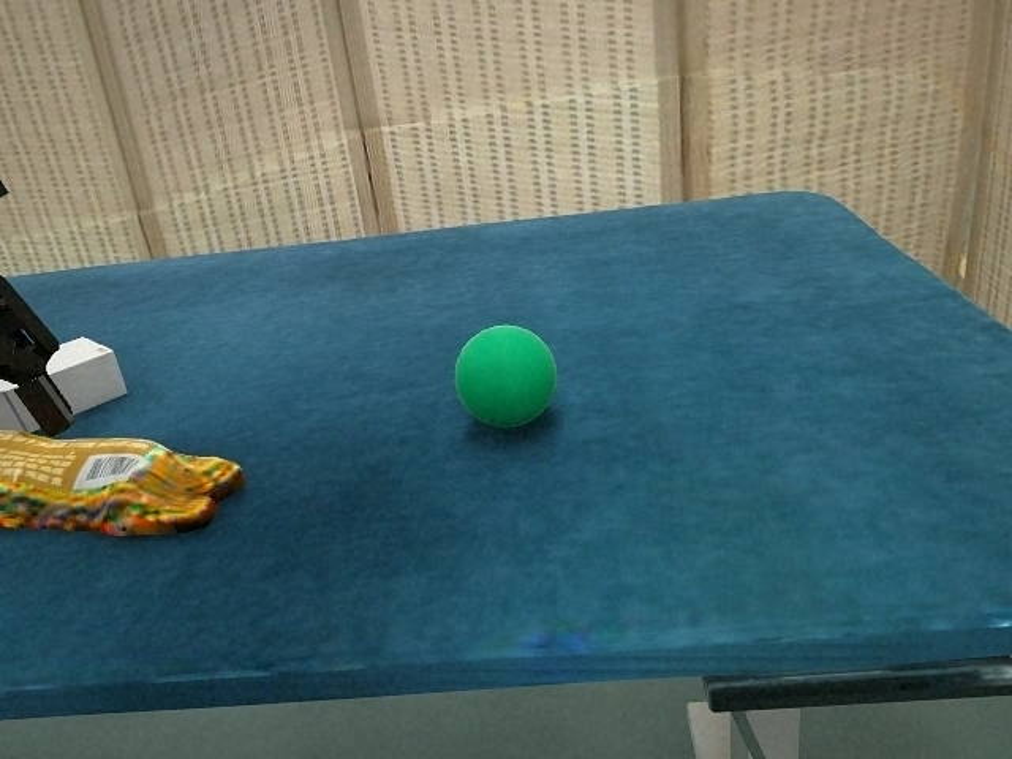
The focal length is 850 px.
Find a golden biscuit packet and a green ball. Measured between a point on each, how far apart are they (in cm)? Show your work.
Golden biscuit packet: pixel (35, 467), depth ≈ 49.5 cm
Green ball: pixel (497, 366), depth ≈ 49.8 cm
Offset in the image plane ≈ 27.4 cm
Depth offset = 49.8 - 49.5 = 0.3 cm
Straight-line distance = sqrt(offset in the image plane^2 + depth offset^2) = sqrt(27.4^2 + 0.3^2) = 27.4 cm
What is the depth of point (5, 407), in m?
0.60
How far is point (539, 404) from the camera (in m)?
0.51
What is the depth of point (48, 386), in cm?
54.5
